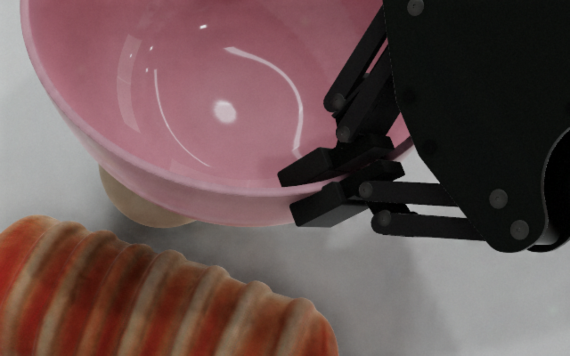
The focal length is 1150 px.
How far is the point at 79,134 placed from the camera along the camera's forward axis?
1.158 ft

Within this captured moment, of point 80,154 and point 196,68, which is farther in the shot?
point 80,154

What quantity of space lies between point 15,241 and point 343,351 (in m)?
0.133

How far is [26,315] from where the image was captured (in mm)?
422

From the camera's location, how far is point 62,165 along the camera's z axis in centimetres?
49.2

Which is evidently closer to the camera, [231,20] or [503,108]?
[503,108]

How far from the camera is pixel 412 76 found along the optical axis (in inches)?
12.76

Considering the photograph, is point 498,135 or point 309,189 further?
point 309,189

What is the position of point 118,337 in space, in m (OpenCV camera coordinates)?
(-0.060, 0.058, 0.417)

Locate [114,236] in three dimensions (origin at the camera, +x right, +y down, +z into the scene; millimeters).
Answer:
(-67, 23, 451)

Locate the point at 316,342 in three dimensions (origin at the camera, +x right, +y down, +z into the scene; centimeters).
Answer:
(1.1, 5.9, 41.6)

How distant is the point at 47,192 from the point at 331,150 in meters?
0.183

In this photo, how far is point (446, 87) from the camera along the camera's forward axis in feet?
1.043

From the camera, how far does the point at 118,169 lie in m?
0.355

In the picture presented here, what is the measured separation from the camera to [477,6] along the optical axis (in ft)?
1.030

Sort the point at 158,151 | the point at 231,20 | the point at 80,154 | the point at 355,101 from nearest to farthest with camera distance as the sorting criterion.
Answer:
the point at 355,101, the point at 158,151, the point at 231,20, the point at 80,154

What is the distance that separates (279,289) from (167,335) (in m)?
0.062

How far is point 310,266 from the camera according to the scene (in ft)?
1.527

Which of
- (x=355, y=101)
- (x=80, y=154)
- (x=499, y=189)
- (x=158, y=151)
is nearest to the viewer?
(x=499, y=189)

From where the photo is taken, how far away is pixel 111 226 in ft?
1.569

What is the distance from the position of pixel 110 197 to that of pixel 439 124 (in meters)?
0.173

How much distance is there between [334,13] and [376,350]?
132mm

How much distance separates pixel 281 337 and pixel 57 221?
0.344 feet
